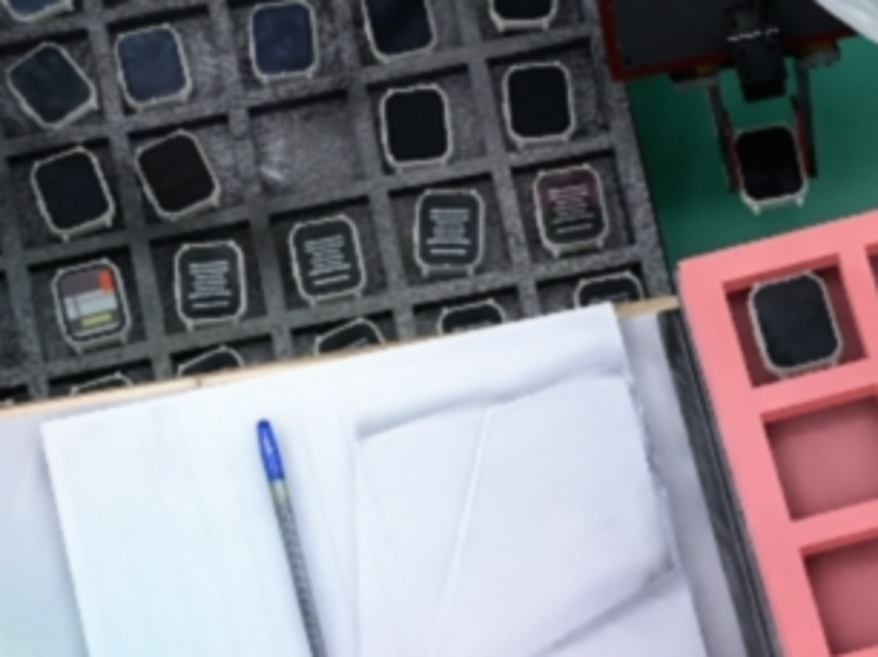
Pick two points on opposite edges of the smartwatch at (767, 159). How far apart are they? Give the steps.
Real span ≈ 4.9 cm
Endpoints: (761, 126), (777, 206)
Span in the image = √((777 − 761)² + (206 − 126)²) = 82 px
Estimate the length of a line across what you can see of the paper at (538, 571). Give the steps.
Real span ≈ 15.9 cm
Endpoints: (359, 620), (673, 536)
Span in the image = √((673 − 359)² + (620 − 536)²) = 325 px
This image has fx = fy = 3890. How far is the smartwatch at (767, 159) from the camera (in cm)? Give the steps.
Depth = focal length × real span / span in the image = 3890 × 4.9 / 82 = 232.5 cm
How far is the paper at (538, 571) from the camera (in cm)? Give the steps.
Depth = focal length × real span / span in the image = 3890 × 15.9 / 325 = 190.3 cm
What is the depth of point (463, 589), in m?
1.905
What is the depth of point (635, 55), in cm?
212.9
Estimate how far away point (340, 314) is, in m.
2.158
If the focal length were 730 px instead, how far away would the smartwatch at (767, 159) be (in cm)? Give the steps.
Depth = focal length × real span / span in the image = 730 × 4.9 / 82 = 43.6 cm
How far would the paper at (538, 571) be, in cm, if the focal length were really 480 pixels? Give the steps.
Depth = focal length × real span / span in the image = 480 × 15.9 / 325 = 23.5 cm
